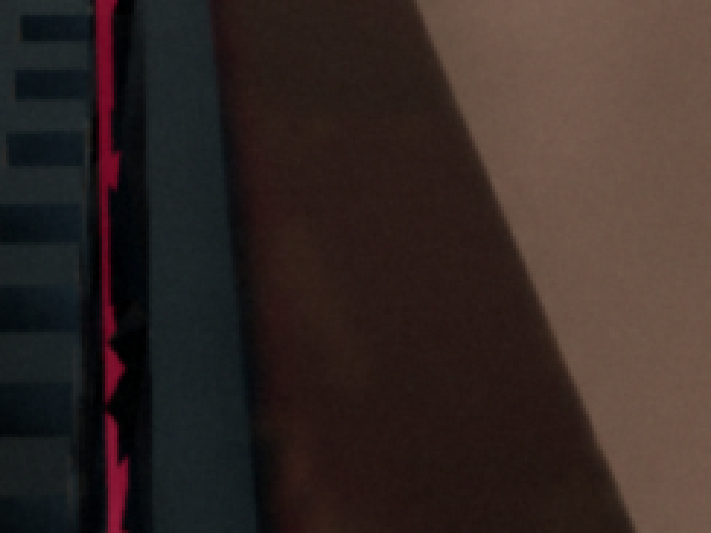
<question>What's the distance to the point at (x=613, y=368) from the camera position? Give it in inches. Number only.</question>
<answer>5</answer>
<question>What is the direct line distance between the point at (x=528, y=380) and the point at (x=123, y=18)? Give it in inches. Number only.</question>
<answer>1</answer>
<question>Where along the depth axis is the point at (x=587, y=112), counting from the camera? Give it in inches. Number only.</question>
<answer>5</answer>
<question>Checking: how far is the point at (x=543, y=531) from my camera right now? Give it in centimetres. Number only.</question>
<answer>4</answer>
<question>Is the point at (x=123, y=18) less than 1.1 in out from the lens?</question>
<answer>no</answer>
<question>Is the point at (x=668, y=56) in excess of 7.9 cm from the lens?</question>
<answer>yes</answer>
